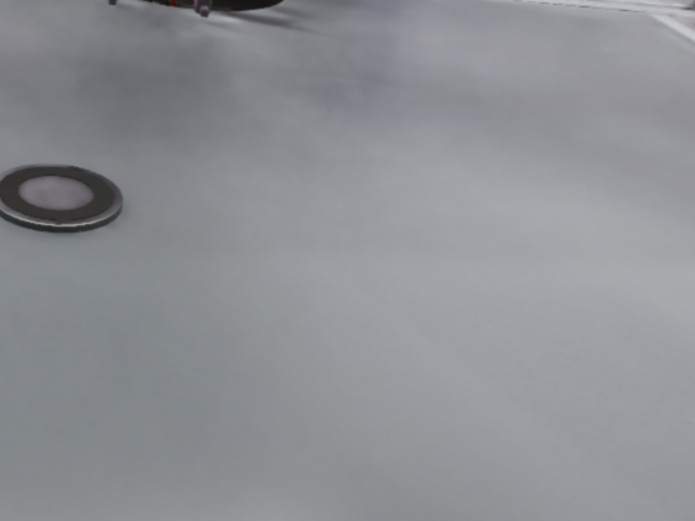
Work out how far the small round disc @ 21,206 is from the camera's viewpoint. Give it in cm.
Approx. 23.9cm.
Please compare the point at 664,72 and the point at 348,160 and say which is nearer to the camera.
The point at 348,160.
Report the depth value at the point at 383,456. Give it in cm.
Approx. 19.0cm.
